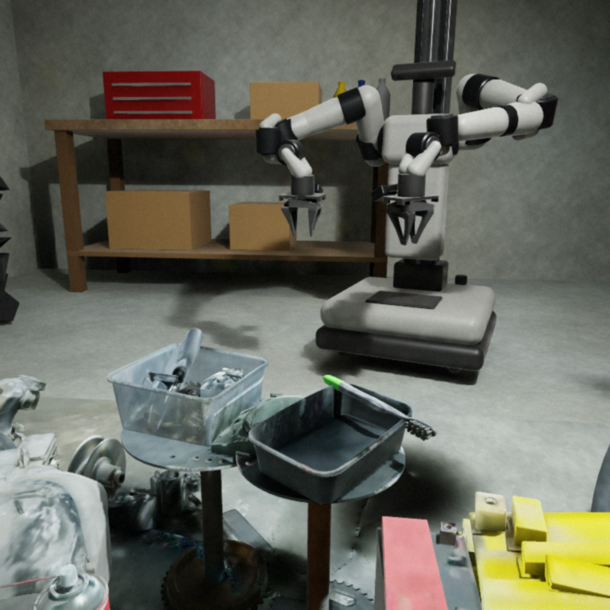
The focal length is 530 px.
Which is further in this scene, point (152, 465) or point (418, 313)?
point (418, 313)

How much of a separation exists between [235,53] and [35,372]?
208.4 centimetres

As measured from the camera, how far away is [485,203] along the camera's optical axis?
2.92m

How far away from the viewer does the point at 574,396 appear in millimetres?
1397

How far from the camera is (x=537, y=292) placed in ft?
8.73

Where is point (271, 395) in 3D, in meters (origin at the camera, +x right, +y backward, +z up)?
(-0.045, -0.700, -0.121)

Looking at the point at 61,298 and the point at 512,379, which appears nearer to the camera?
the point at 512,379

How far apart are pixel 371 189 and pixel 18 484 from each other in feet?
8.48

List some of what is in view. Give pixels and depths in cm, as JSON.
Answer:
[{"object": "flat metal strip", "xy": [254, 538], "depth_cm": 83.6}, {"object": "brown toothed disc", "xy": [208, 574], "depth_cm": 73.7}, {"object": "screwdriver", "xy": [194, 337], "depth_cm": 76.3}, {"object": "black plastic tub", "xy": [325, 442], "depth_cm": 59.7}, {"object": "dark engine component", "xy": [119, 510], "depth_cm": 84.3}, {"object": "spray can", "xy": [73, 588], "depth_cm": 47.3}]

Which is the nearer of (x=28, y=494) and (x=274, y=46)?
(x=28, y=494)

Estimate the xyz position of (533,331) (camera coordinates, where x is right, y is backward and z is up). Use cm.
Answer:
(86.2, -198.7, -10.0)

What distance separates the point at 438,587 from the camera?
0.33 meters

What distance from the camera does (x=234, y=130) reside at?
236.1cm

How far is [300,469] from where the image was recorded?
49.6 centimetres

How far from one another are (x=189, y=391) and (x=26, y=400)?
302mm

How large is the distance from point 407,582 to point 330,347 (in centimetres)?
123.9

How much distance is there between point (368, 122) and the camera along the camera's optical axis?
5.005 feet

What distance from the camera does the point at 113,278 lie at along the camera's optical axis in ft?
9.67
